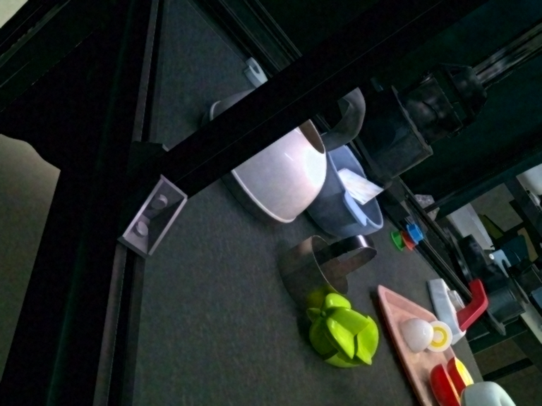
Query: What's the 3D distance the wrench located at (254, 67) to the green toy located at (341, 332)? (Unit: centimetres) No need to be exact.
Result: 38 centimeters
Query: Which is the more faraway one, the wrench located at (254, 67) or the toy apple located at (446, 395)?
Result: The wrench
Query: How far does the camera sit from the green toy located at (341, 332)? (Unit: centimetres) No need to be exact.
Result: 42 centimeters
